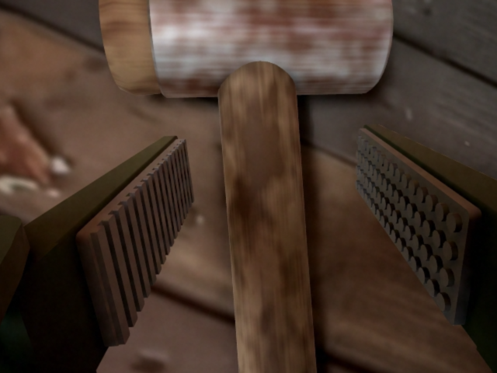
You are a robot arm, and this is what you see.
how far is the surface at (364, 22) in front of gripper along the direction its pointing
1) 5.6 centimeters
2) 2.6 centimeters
2
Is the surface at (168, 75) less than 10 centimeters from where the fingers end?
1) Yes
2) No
1
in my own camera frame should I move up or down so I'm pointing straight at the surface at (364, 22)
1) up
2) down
1
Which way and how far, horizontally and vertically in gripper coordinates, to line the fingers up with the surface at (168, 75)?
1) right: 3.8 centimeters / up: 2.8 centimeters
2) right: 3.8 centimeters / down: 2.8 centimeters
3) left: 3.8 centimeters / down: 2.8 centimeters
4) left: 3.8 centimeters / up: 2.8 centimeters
4
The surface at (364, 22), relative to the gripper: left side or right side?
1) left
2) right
2
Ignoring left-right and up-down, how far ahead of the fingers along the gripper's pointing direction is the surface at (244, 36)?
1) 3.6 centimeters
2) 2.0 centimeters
2
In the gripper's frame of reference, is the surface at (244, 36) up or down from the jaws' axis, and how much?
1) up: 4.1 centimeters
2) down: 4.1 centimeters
1
